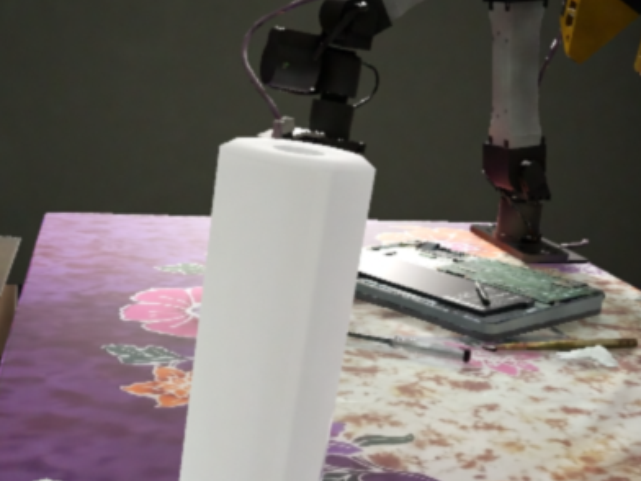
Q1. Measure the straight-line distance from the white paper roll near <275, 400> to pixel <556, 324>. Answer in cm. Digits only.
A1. 70.3

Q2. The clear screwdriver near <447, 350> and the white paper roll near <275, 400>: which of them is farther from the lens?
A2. clear screwdriver

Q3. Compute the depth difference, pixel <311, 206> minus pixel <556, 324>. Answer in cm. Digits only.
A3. -66.3

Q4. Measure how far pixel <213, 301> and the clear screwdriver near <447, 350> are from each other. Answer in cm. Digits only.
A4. 53.0

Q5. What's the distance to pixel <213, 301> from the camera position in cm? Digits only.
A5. 50.8

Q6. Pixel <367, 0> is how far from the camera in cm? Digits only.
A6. 132.4

